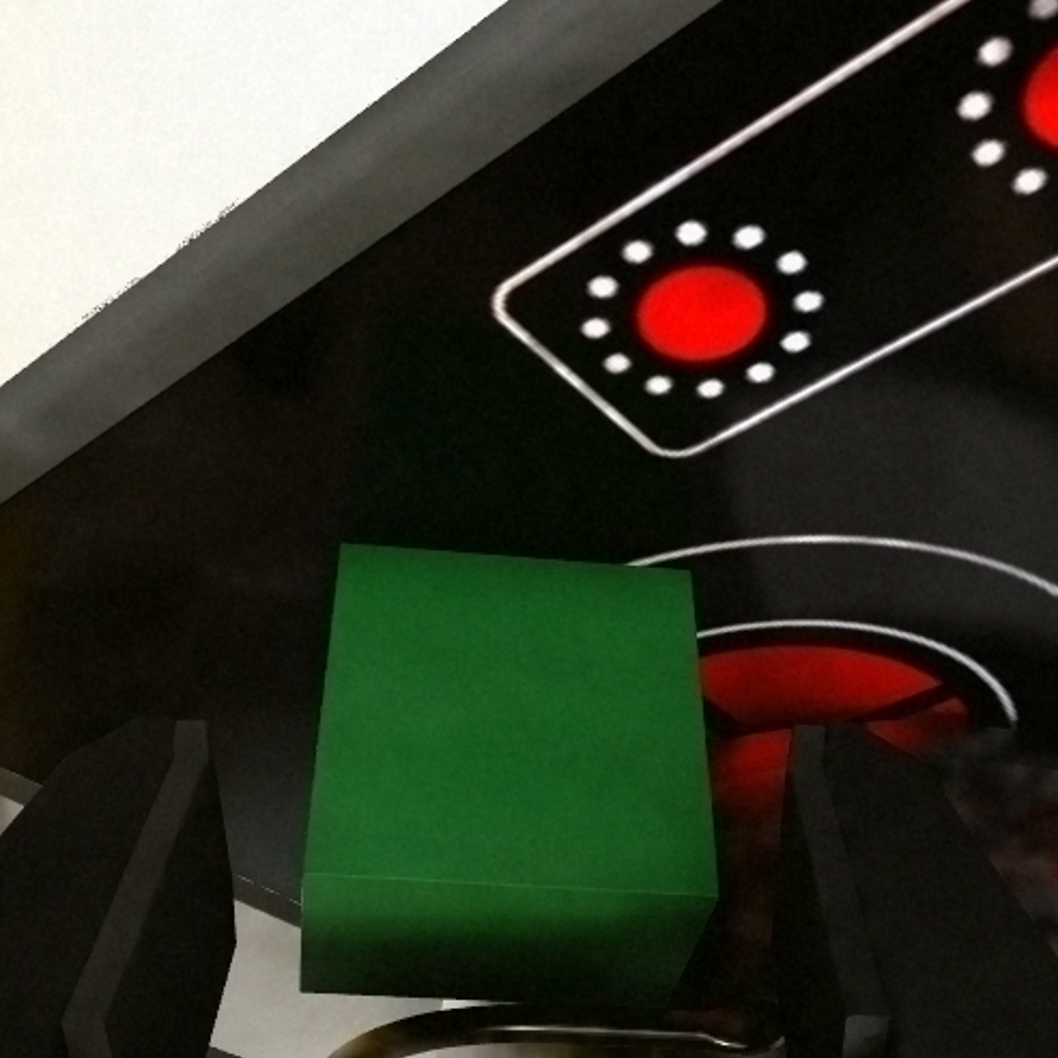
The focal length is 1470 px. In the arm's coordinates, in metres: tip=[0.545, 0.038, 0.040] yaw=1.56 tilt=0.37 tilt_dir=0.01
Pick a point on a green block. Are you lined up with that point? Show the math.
Green block: at (469, 736)
Spot straight below the gripper: (506, 559)
Error right in the picture ≈ -0.003 m
Error up in the picture ≈ 0.001 m
Picture right, in the arm's axes = (cos(yaw), sin(yaw)) = (cos(1.56), sin(1.56)) = (0.011, 1.000)
Picture up, in the arm's axes = (-sin(yaw), cos(yaw)) = (-1.000, 0.011)
Move = error right × picture right + error up × picture up = -0.003 × (0.011, 1.000) + 0.001 × (-1.000, 0.011) = (-0.001, -0.003) m
New position = tip + move = (0.545, 0.038) + (-0.001, -0.003) = (0.544, 0.035) m
Length of the move = √((-0.001)² + (-0.003)²) = 0.003 m
Lined up (within 0.02 m)? 0.003 < 0.02, so yes
